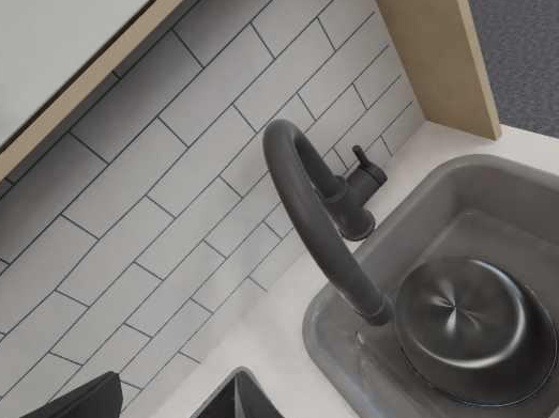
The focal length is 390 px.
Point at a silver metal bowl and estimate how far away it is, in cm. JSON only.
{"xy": [499, 320], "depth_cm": 29.0}
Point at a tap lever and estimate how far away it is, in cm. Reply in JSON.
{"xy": [369, 169], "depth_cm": 36.3}
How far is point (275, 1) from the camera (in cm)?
29.5
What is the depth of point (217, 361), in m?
0.39
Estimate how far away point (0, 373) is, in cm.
30.6
